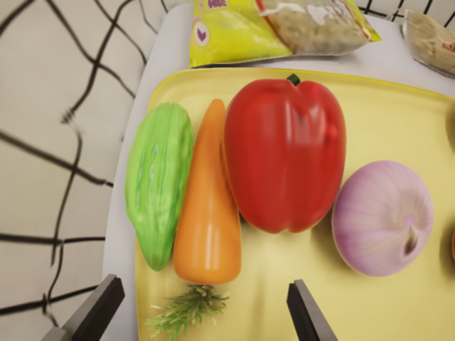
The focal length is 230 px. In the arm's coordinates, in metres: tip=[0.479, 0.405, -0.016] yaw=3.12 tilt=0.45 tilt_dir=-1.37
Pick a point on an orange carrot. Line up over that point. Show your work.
Orange carrot: at (212, 253)
Going straight down, the gripper lands at: (212, 281)
Offset right in the image ~ 0.001 m
Offset up in the image ~ 0.018 m
Image right, in the arm's axes = (cos(yaw), sin(yaw)) = (cos(3.12), sin(3.12)) = (-1.000, 0.022)
Image up, in the arm's axes = (-sin(yaw), cos(yaw)) = (-0.022, -1.000)
Move = offset right * image right + offset up * image up = 0.001 * (-1.000, 0.022) + 0.018 * (-0.022, -1.000) = (-0.001, -0.018) m
New position = tip + move = (0.479, 0.405) + (-0.001, -0.018) = (0.478, 0.387) m
Distance to move = sqrt((-0.001)**2 + (-0.018)**2) = 0.018 m
Lined up already (within 0.02 m)? 0.018 < 0.02, so yes
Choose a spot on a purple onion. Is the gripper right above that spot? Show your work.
Purple onion: at (372, 204)
Going straight down, the gripper lands at: (212, 281)
Offset right in the image ~ 0.093 m
Offset up in the image ~ 0.042 m
Image right, in the arm's axes = (cos(yaw), sin(yaw)) = (cos(3.12), sin(3.12)) = (-1.000, 0.022)
Image up, in the arm's axes = (-sin(yaw), cos(yaw)) = (-0.022, -1.000)
Move = offset right * image right + offset up * image up = 0.093 * (-1.000, 0.022) + 0.042 * (-0.022, -1.000) = (-0.094, -0.040) m
New position = tip + move = (0.479, 0.405) + (-0.094, -0.040) = (0.385, 0.365) m
Distance to move = sqrt((-0.094)**2 + (-0.040)**2) = 0.102 m
Lined up (within 0.02 m)? 0.102 >= 0.02, so no
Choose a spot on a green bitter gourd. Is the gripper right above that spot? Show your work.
Green bitter gourd: at (168, 138)
Going straight down, the gripper lands at: (212, 281)
Offset right in the image ~ -0.030 m
Offset up in the image ~ 0.091 m
Image right, in the arm's axes = (cos(yaw), sin(yaw)) = (cos(3.12), sin(3.12)) = (-1.000, 0.022)
Image up, in the arm's axes = (-sin(yaw), cos(yaw)) = (-0.022, -1.000)
Move = offset right * image right + offset up * image up = -0.030 * (-1.000, 0.022) + 0.091 * (-0.022, -1.000) = (0.028, -0.092) m
New position = tip + move = (0.479, 0.405) + (0.028, -0.092) = (0.507, 0.313) m
Distance to move = sqrt(0.028**2 + (-0.092)**2) = 0.096 m
Lined up (within 0.02 m)? 0.096 >= 0.02, so no
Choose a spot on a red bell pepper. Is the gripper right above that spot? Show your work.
Red bell pepper: at (264, 146)
Going straight down, the gripper lands at: (212, 281)
Offset right in the image ~ 0.030 m
Offset up in the image ~ 0.072 m
Image right, in the arm's axes = (cos(yaw), sin(yaw)) = (cos(3.12), sin(3.12)) = (-1.000, 0.022)
Image up, in the arm's axes = (-sin(yaw), cos(yaw)) = (-0.022, -1.000)
Move = offset right * image right + offset up * image up = 0.030 * (-1.000, 0.022) + 0.072 * (-0.022, -1.000) = (-0.032, -0.071) m
New position = tip + move = (0.479, 0.405) + (-0.032, -0.071) = (0.447, 0.334) m
Distance to move = sqrt((-0.032)**2 + (-0.071)**2) = 0.078 m
Lined up (within 0.02 m)? 0.078 >= 0.02, so no
